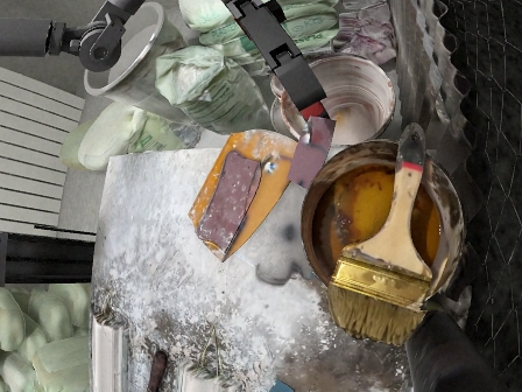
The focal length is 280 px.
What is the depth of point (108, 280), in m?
0.552
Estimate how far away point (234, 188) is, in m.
0.429
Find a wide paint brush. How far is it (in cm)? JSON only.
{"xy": [385, 280], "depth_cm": 24.3}
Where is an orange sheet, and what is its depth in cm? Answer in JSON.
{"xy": [282, 154], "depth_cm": 40.4}
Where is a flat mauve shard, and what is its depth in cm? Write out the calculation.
Location: (311, 135)
Endpoints: (295, 146), (327, 156)
Apparent size = √((327 - 295)² + (156 - 146)²) = 34 px
True size ≈ 4.8 cm
Depth = focal length · true size / apparent size = 280 · 4.8 / 34 = 39.5 cm
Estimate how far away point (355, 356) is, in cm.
32.5
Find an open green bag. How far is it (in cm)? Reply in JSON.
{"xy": [234, 93], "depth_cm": 102.7}
